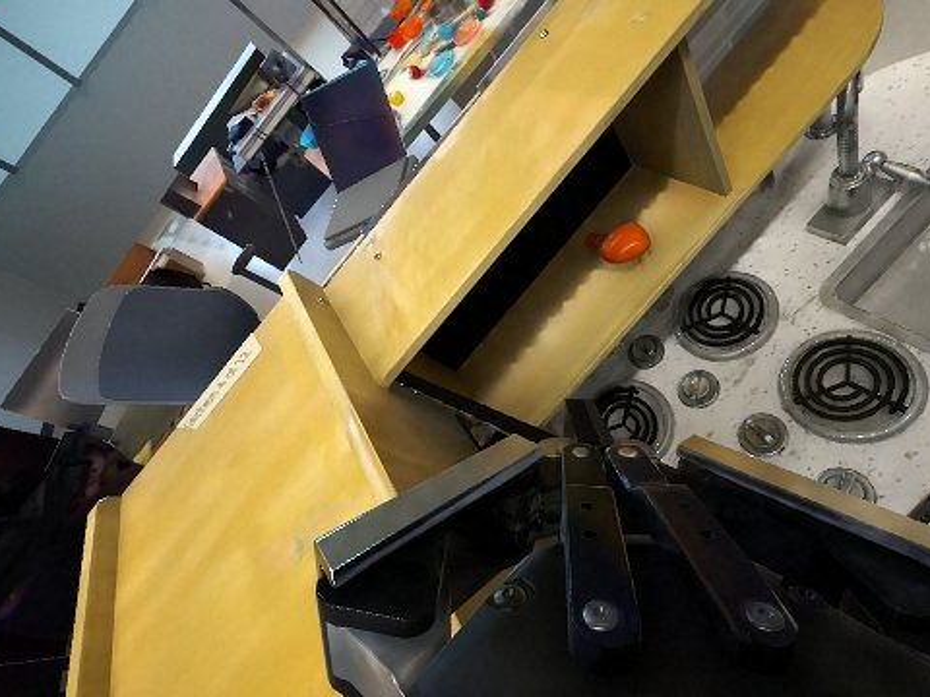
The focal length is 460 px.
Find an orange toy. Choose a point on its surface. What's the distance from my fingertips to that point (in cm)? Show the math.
Where the fingertips would meet: pixel (577, 419), depth ≈ 17.1 cm
Orange toy: pixel (628, 237), depth ≈ 43.2 cm
Ahead = object depth - fingertip depth = 43.2 - 17.1 = 26.1 cm
Right of the fingertips ≈ 8.9 cm
Down from the fingertips ≈ -13.0 cm
Distance = √(ahead² + right² + down²) = √(26.1² + 8.9² + (-13.0)²) = 30.5 cm
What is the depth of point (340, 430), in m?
0.29
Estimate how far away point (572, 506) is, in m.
0.10
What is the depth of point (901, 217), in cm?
56.6
